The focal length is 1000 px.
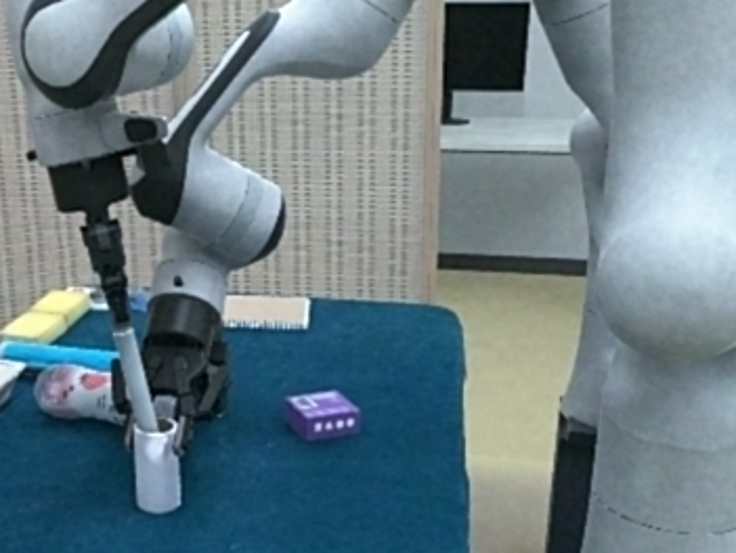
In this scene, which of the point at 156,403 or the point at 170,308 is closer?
the point at 170,308

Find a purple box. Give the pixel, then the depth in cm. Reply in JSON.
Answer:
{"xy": [315, 409], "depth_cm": 123.6}

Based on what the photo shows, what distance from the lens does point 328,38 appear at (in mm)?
1044

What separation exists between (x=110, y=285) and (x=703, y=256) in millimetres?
514

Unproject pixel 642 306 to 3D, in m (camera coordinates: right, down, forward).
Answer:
(0.167, 0.019, 0.658)

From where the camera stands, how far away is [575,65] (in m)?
1.160

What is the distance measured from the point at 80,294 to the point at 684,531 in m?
1.159

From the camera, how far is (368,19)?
104.7 cm

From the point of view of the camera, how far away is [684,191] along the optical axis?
0.670 metres

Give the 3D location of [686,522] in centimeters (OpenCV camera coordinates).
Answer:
(22.4, 17.7, 76.0)

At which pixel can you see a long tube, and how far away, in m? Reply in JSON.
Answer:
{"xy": [126, 355], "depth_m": 0.988}

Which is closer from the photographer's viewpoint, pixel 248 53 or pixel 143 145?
pixel 143 145

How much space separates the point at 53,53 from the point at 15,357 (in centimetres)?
69.1

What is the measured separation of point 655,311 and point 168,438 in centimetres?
53.8

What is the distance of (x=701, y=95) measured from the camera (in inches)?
26.87

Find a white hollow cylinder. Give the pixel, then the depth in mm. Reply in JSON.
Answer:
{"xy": [158, 482], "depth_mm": 1015}

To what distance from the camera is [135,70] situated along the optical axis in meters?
0.823

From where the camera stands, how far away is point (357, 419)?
1243 mm

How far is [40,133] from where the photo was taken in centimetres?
90.4

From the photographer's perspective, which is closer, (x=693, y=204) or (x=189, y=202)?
(x=693, y=204)
